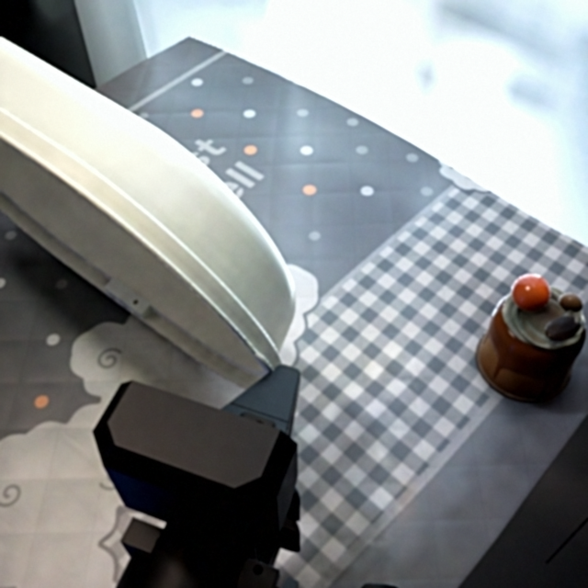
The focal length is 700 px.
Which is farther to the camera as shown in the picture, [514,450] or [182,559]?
[514,450]

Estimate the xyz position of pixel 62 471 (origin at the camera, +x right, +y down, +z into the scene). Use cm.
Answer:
(-14.1, 10.8, 42.4)

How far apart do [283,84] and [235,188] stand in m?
0.138

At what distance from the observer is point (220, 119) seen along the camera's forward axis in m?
0.613

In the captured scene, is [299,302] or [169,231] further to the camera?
[299,302]

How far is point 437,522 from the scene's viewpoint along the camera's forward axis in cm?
40.0

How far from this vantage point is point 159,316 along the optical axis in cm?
48.2

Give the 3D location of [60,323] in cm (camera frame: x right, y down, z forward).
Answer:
(-16.3, 2.1, 48.8)

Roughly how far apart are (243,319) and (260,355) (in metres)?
0.021

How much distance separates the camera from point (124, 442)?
8.24 inches

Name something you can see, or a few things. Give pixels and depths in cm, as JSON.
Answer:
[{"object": "chocolate cake", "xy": [526, 332], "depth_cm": 40.9}, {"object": "white container", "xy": [139, 194], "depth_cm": 28.9}]

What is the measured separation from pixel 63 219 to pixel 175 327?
4.89 inches

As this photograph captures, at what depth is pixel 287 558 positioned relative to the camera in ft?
1.274

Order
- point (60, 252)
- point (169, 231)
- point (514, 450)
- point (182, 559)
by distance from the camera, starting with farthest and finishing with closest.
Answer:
1. point (60, 252)
2. point (514, 450)
3. point (169, 231)
4. point (182, 559)

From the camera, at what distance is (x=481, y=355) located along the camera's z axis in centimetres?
45.5

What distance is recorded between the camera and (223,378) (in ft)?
1.510

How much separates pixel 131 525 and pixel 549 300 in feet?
0.914

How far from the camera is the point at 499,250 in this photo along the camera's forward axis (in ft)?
1.702
